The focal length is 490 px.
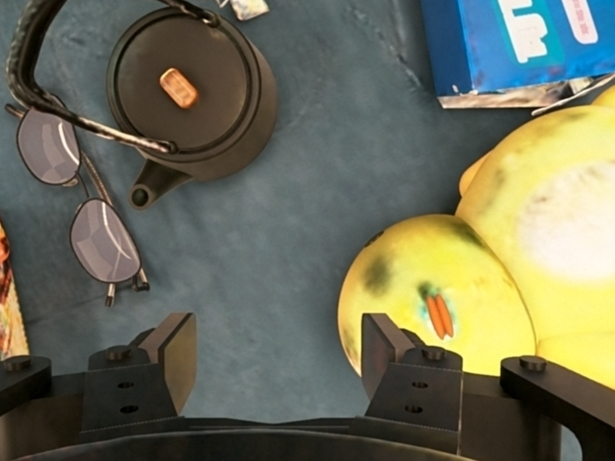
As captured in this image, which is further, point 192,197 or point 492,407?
point 192,197

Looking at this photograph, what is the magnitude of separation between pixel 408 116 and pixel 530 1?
0.088m

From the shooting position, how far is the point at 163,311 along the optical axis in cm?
30.9

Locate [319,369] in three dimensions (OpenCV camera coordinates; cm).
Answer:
(0.7, 8.9, 31.7)

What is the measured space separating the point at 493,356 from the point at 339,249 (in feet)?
0.389

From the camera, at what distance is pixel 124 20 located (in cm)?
29.3

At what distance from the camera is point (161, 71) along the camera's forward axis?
24.2cm

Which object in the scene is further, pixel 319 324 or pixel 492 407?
pixel 319 324

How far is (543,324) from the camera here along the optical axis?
234 mm

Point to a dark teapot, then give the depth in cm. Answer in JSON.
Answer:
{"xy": [178, 164], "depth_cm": 25.3}

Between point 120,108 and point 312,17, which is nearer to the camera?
point 120,108

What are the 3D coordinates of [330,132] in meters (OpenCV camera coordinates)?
(0.014, -0.062, 0.305)

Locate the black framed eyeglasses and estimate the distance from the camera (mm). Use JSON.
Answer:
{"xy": [51, 159], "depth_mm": 282}

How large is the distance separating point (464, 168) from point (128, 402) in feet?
0.918

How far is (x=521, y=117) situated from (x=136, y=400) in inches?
11.96

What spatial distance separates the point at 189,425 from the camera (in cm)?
7.8

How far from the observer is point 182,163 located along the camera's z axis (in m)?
0.248

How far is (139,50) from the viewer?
0.788 ft

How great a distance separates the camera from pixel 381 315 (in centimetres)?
14.3
